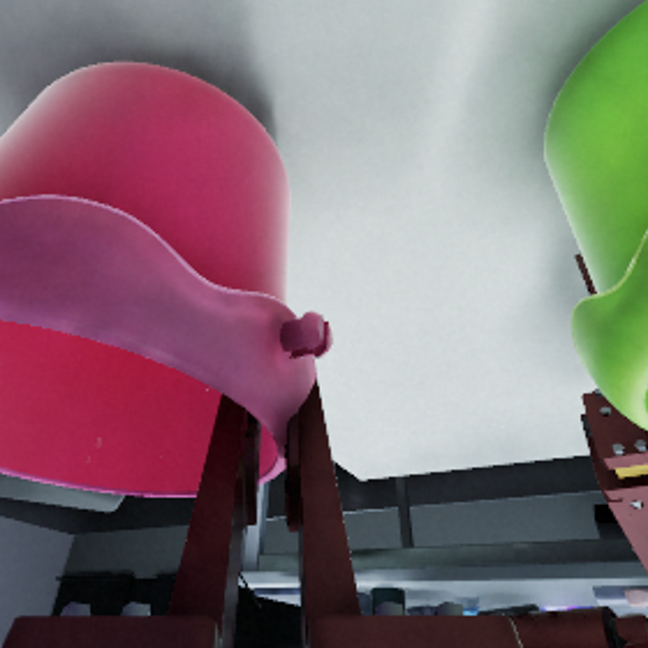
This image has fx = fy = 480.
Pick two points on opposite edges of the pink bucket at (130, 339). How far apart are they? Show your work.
Physical size ≈ 13.3 cm
Edge pixels: (4, 474), (162, 67)
Size in pixels = √((162 - 4)² + (474 - 67)²) = 437 px
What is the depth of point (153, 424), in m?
0.170
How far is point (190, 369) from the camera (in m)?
0.085
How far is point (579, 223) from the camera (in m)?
0.143
